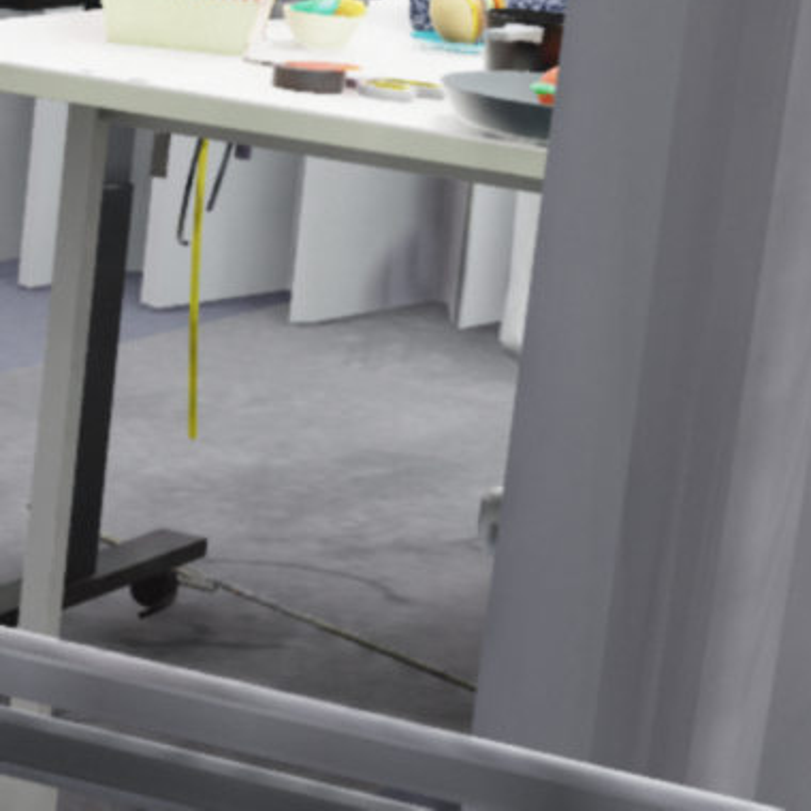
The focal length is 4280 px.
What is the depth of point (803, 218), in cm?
238.1
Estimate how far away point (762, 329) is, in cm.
238.7
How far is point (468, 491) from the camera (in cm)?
599.1
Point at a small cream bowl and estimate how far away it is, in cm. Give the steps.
Pixel: (334, 33)
Endpoints: (288, 24), (353, 35)
Apparent span = √((353 - 288)² + (35 - 24)²) = 66 px
Real span ≈ 6.5 cm
Depth = focal length · real span / apparent span = 4280 · 6.5 / 66 = 421.5 cm
